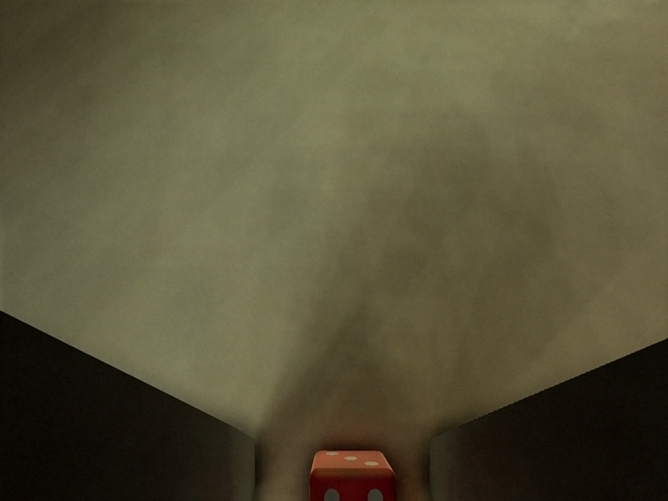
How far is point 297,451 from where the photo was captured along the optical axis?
0.067m

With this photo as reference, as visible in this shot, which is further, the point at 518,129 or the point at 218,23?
the point at 218,23

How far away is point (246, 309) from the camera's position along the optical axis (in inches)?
3.12

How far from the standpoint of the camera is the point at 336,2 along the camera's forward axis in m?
0.133

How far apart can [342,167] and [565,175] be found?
0.073 m

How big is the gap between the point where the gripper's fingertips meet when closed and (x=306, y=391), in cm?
1.6

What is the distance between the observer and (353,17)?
0.422ft

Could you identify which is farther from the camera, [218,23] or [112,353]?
[218,23]

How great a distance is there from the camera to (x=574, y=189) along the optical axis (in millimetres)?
94

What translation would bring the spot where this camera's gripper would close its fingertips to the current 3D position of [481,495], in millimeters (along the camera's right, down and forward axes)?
(19, -11, -22)

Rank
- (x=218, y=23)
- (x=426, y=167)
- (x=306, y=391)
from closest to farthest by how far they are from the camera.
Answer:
(x=306, y=391)
(x=426, y=167)
(x=218, y=23)

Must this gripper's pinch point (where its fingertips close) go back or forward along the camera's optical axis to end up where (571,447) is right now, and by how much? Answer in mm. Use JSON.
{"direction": "back", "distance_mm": 37}

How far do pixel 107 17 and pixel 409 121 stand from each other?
0.459 feet

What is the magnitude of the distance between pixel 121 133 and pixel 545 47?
169 millimetres

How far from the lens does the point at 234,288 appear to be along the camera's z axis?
8.2cm

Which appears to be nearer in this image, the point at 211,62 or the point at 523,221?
the point at 523,221

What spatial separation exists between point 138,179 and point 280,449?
9.1cm

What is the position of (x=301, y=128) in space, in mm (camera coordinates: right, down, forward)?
(-11, -43, 104)

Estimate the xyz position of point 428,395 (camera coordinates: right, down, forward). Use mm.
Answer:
(23, 35, 71)

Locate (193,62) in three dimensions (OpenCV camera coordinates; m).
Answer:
(-0.056, -0.075, 0.118)

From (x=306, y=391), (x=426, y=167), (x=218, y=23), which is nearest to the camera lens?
(x=306, y=391)

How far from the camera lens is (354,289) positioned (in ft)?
0.267

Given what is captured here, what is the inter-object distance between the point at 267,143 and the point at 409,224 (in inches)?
2.19

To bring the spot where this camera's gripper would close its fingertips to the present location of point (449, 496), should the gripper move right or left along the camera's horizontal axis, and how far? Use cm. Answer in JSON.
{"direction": "right", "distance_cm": 1.9}

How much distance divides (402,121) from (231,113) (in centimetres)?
6.2

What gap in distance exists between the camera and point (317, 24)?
127 millimetres

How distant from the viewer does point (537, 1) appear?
0.134m
